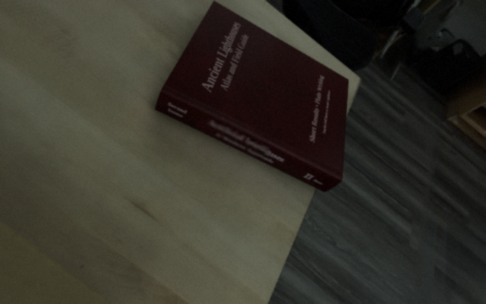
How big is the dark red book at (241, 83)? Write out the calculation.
Physical size ≈ 24.0 cm
Endpoints: (182, 54), (345, 135)
Size in the image = sqrt((345 - 182)^2 + (135 - 54)^2) = 182 px
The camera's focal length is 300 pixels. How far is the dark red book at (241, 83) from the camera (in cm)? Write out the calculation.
Depth = focal length * physical size / size in the image = 300 * 24.0 / 182 = 39.6 cm
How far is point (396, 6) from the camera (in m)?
1.234
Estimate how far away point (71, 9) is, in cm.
36.2
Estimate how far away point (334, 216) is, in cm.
153.4
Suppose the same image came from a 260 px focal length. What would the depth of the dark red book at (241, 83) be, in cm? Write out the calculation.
Depth = focal length * physical size / size in the image = 260 * 24.0 / 182 = 34.3 cm
